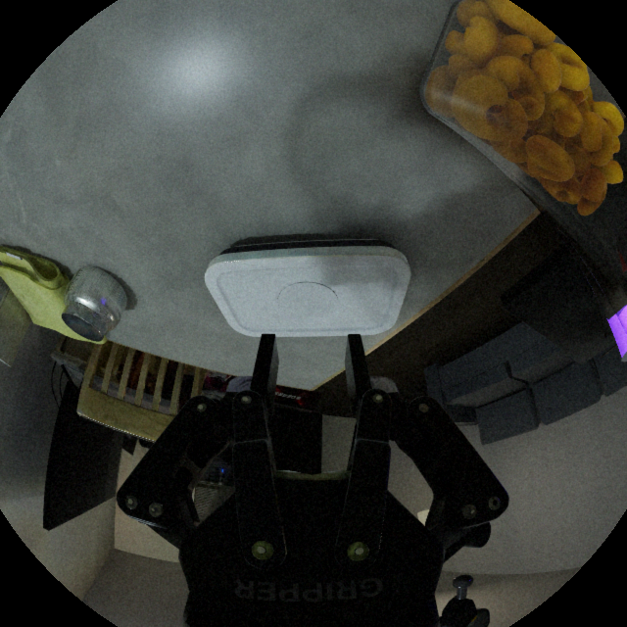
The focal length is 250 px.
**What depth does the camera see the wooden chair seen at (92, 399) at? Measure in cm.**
About 55.9 centimetres

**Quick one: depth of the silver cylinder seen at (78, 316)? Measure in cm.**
About 18.6 centimetres

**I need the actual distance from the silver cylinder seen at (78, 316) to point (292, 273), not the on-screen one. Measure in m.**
About 0.232 metres

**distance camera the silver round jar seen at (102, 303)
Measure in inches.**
About 8.1 inches

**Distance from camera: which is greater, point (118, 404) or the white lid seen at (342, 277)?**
Point (118, 404)

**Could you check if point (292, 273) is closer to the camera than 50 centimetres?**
Yes

